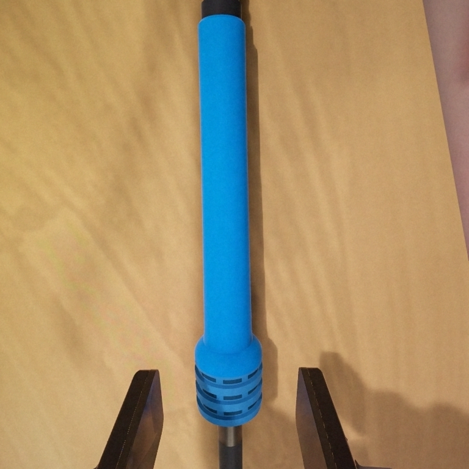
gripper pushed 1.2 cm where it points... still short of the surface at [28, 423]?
Yes

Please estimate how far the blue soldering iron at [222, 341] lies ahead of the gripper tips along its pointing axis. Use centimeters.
The blue soldering iron is 1.0 cm ahead.

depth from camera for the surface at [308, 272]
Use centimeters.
About 11.6 cm from the camera.

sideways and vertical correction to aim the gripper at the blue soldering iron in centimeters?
Approximately 0.2 cm left and 1.0 cm up.

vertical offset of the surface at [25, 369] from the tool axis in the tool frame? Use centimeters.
Move 1.8 cm down.

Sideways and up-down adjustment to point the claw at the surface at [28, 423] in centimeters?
Jog 8.8 cm left and 4.6 cm down.

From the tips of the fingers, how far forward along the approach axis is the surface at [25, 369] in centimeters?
2.9 cm in the pointing direction.

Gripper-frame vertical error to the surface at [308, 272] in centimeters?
2.5 cm up.

